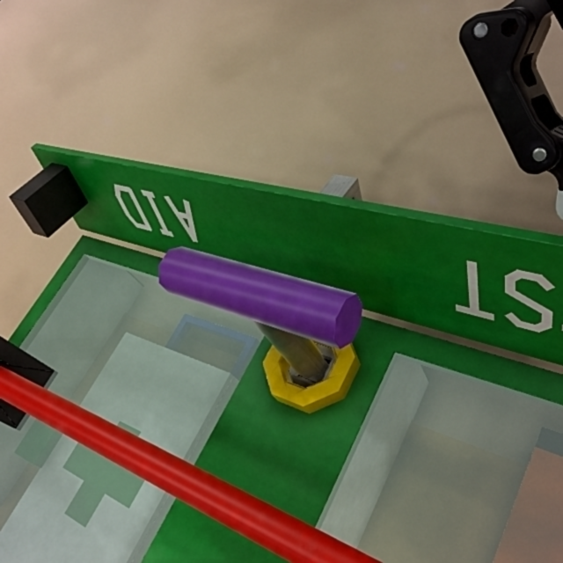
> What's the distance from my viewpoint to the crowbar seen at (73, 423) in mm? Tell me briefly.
Close to 222 millimeters.
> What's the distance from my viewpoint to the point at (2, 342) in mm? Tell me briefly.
Close to 261 millimeters.
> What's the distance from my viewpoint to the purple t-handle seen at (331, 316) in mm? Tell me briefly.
Close to 167 millimeters.
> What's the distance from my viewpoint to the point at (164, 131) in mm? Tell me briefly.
Close to 440 millimeters.
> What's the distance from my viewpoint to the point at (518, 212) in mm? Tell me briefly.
Close to 296 millimeters.
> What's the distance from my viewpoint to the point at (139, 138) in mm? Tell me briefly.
Close to 447 millimeters.
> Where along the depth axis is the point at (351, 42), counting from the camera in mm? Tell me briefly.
That's 413 millimeters.
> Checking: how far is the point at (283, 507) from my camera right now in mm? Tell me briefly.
Somewhere near 211 millimeters.
